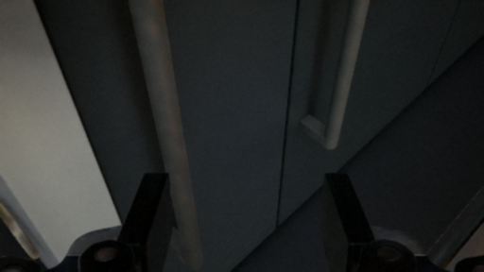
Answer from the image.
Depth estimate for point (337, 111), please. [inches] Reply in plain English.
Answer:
In this image, the depth of point (337, 111) is roughly 15.8 in.
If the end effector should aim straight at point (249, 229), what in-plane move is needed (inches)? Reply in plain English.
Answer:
The lateral and vertical move bringing the gripper in line with point (249, 229) is 0.2 in right and 8.2 in down.
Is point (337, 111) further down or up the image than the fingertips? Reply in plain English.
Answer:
Point (337, 111) is further up in the image.
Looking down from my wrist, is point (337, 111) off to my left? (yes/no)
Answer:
no
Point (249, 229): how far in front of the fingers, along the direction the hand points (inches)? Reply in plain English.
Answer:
Projected onto the approach axis, the distance from the fingertips to point (249, 229) comes to 11.5 in.
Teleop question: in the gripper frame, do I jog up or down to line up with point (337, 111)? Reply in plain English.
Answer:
In the gripper's frame, pointing straight at point (337, 111) requires the gripper to move down.
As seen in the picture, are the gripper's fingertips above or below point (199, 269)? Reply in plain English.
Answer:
The gripper's fingertips appear above point (199, 269) in the picture.
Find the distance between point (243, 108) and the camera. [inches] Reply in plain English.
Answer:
The depth at point (243, 108) is 14.2 in.
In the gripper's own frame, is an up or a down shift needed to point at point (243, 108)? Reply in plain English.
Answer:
For pointing at point (243, 108), the required vertical shift in the end effector's frame is down.
